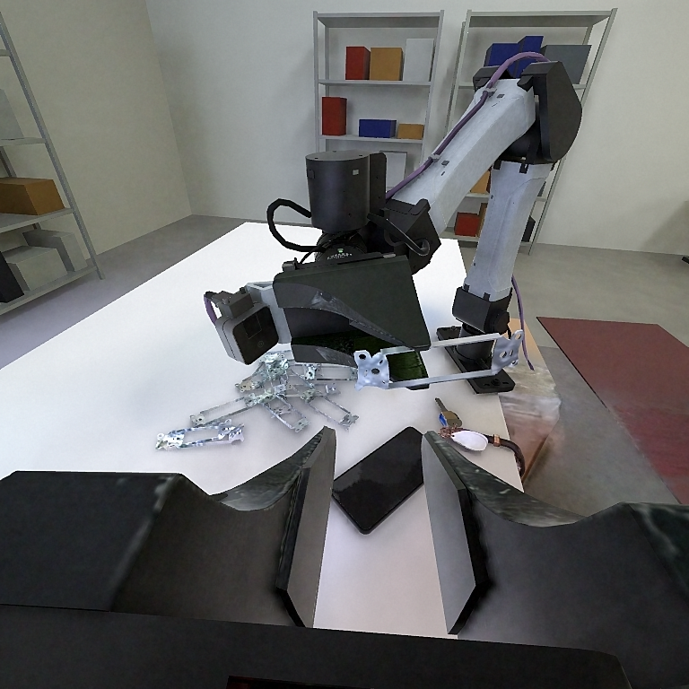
1. Is my end effector aligned on point (x=305, y=274) inside 2 cm?
No
2. Is the gap between the fingertips and the black phone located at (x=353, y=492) smaller than 50 cm?
Yes
3. sideways offset point (x=388, y=482) vs gripper
It's 3.5 cm to the right.
